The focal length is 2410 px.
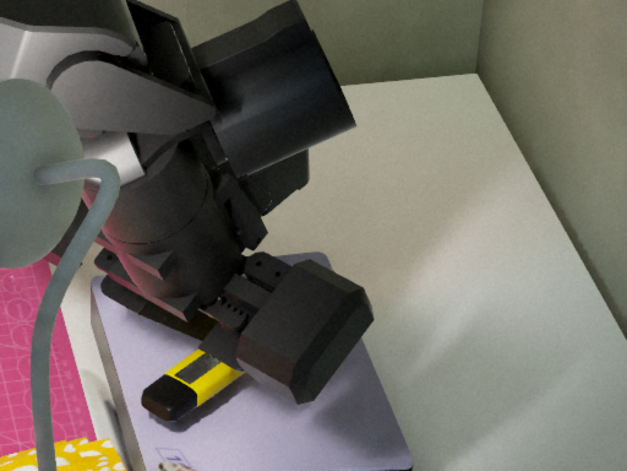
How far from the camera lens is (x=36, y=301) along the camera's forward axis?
53.69 inches

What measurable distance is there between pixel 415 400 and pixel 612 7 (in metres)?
0.250

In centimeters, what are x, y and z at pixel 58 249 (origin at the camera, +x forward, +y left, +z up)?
(121.2, 12.8, -0.7)

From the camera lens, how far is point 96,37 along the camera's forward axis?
103.5 cm

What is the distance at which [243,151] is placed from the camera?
109.3cm

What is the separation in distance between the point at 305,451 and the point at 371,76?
0.434 metres

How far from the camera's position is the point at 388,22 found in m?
1.583

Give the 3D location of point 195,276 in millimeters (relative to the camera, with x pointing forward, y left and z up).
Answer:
(1155, 57, -20)

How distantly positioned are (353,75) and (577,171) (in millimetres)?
212

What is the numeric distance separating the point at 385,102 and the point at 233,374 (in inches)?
13.99

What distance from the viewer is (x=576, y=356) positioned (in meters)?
1.355

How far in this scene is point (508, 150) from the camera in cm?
151.7

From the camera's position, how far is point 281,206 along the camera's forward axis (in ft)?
4.774

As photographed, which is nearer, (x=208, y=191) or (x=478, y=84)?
(x=208, y=191)

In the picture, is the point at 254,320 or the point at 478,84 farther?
the point at 478,84

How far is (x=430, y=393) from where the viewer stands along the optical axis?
1.322 m

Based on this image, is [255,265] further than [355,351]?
No

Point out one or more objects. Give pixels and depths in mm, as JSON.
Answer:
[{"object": "white desk lamp", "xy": [56, 173], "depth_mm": 898}, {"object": "lavender box", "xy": [135, 463], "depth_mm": 1249}]
